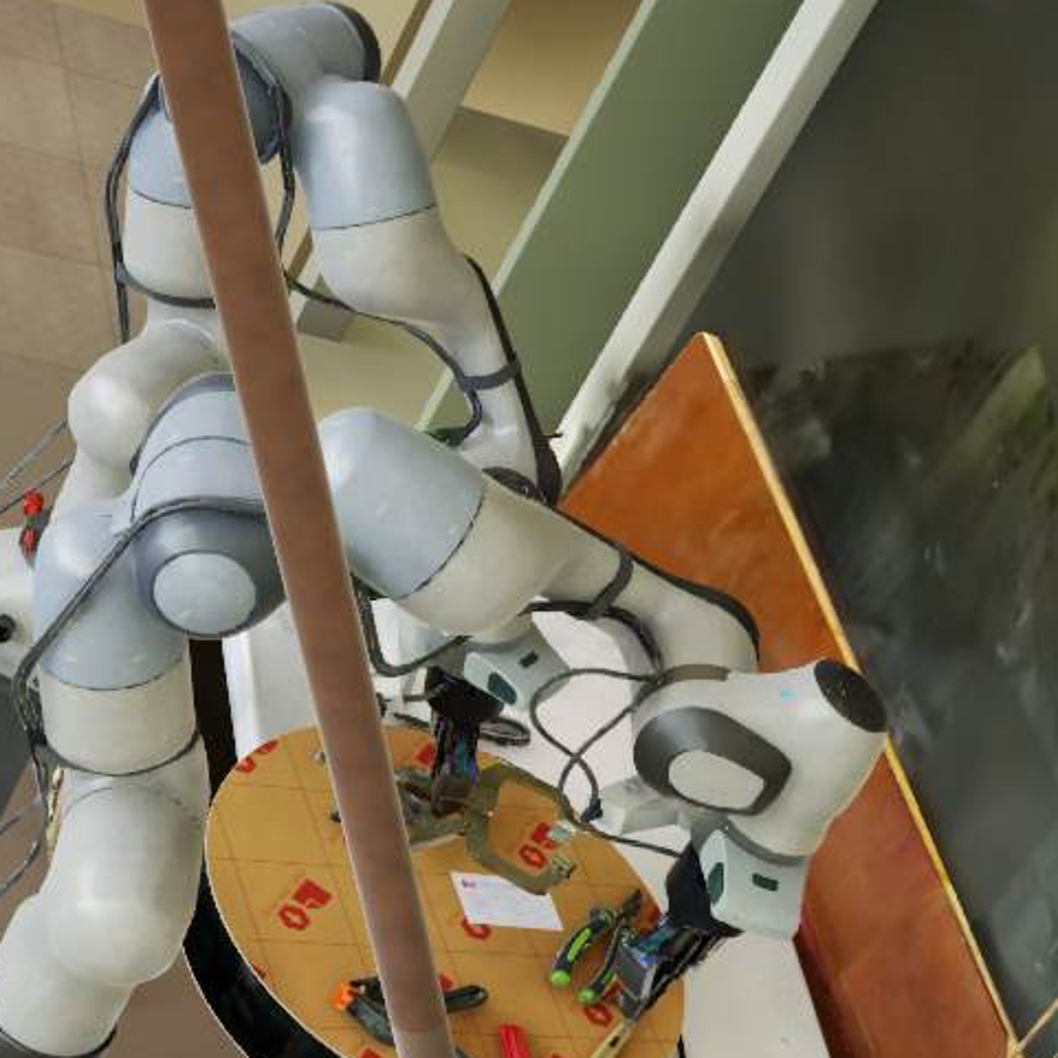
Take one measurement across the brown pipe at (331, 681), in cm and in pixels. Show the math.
Actual span ≈ 3.8 cm
Edges: (308, 687), (371, 672)
Apparent span = sqrt((371 - 308)^2 + (687 - 672)^2) = 65 px
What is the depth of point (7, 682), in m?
2.757
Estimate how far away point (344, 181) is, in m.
2.376
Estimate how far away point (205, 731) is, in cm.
382.1
